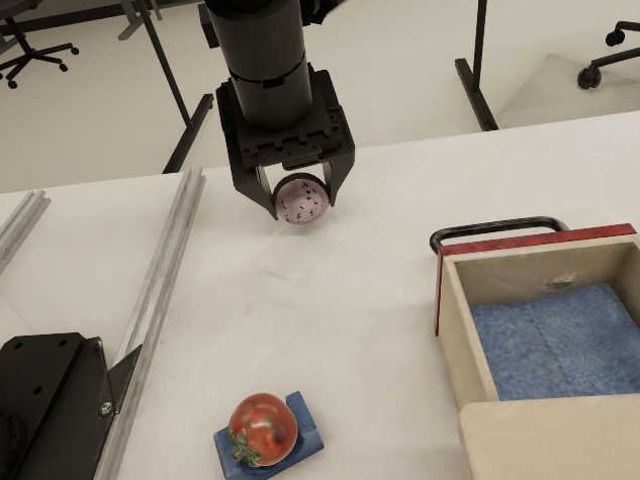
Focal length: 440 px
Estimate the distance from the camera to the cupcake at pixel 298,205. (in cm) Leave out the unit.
39.6
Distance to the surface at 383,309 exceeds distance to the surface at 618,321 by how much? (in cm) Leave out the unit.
9.4
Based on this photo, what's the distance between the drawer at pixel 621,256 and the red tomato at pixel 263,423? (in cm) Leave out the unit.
23.3
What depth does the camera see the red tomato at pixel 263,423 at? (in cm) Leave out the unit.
25.0
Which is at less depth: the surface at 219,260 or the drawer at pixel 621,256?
drawer at pixel 621,256
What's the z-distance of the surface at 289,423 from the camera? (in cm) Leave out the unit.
25.8
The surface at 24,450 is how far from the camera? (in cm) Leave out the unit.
28.5
